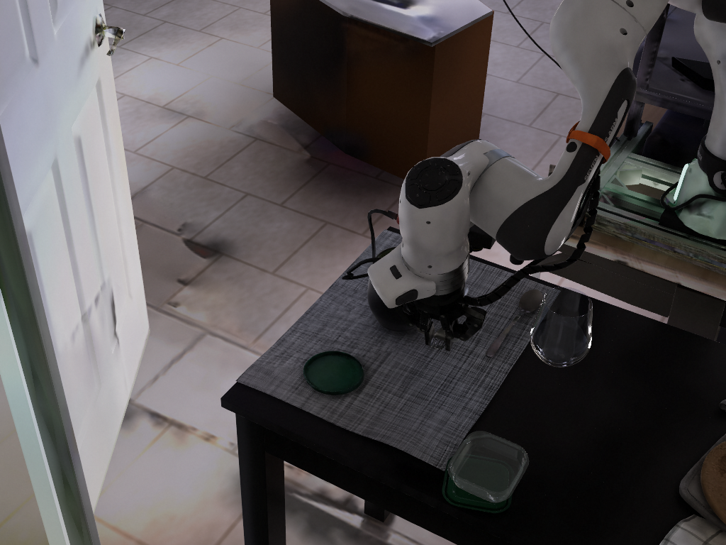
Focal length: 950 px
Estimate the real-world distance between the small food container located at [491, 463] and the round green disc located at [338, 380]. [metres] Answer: 0.26
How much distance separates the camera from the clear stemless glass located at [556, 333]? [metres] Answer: 1.36
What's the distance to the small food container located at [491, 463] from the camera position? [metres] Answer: 1.26
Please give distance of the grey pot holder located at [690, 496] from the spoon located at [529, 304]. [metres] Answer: 0.42
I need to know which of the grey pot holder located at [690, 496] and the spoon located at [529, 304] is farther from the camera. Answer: spoon
